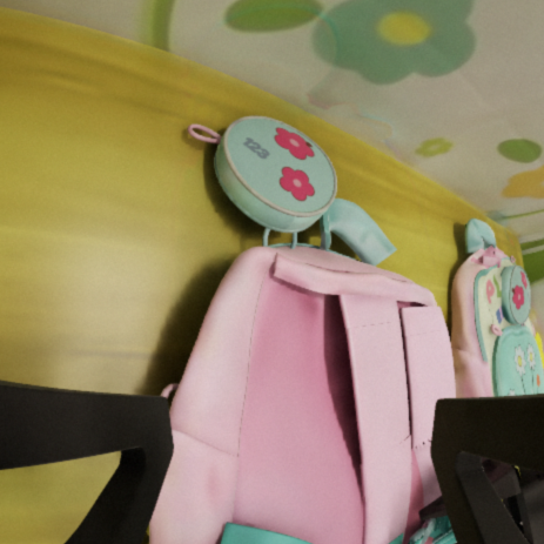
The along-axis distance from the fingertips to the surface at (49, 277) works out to 8 centimeters.
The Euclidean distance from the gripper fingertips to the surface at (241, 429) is 11 centimeters.
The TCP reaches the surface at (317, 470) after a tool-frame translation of 1 centimeter right, 8 centimeters down and 11 centimeters forward.
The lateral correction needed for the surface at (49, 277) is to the left.
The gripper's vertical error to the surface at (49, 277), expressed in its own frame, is 3 centimeters up.
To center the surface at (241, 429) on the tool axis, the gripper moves 3 centimeters left and 5 centimeters down.
